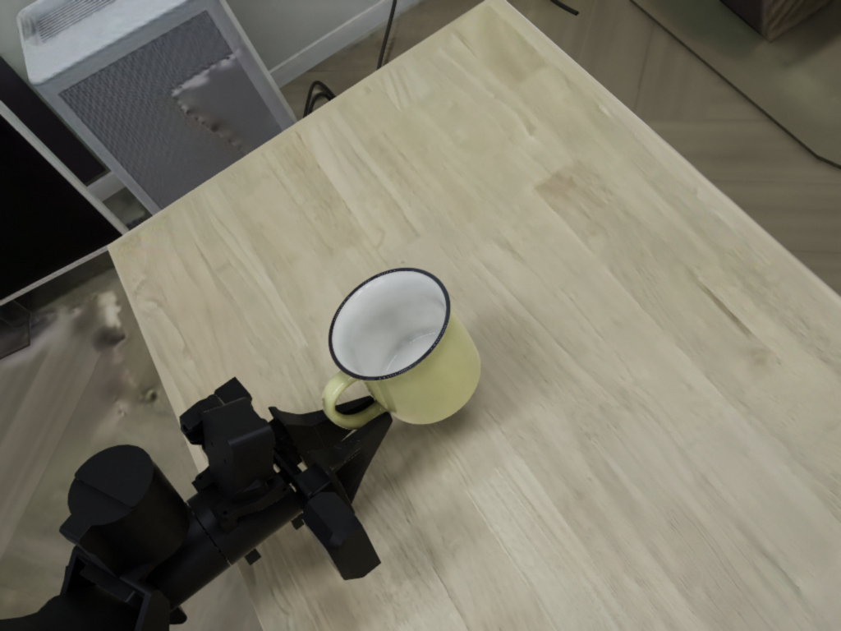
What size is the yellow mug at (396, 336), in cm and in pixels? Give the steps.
Physical span ≈ 11.5 cm
Edges: (391, 269), (404, 421)
Span in the image = √((404 − 391)² + (421 − 269)²) = 153 px
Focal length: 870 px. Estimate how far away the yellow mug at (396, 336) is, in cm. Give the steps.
Depth = focal length × physical span / span in the image = 870 × 11.5 / 153 = 65.4 cm
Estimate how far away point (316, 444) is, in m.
0.669
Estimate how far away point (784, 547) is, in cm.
58.8
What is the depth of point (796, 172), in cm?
153.1
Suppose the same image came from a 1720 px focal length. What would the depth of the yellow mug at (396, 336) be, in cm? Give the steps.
Depth = focal length × physical span / span in the image = 1720 × 11.5 / 153 = 129.3 cm
